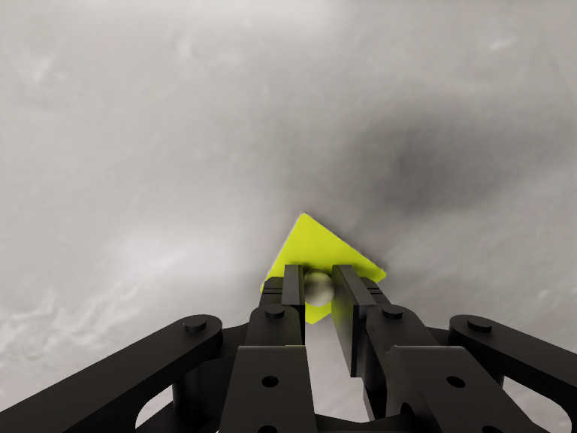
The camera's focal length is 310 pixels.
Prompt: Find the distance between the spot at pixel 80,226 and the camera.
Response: Estimated at 11.9 centimeters.

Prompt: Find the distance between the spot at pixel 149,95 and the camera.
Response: Estimated at 10.2 centimeters.

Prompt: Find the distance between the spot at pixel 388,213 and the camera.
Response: Estimated at 11.8 centimeters.

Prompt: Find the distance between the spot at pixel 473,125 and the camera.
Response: Estimated at 10.6 centimeters.

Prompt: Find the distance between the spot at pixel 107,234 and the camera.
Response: Estimated at 12.1 centimeters.

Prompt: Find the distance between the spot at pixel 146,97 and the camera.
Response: Estimated at 10.2 centimeters.

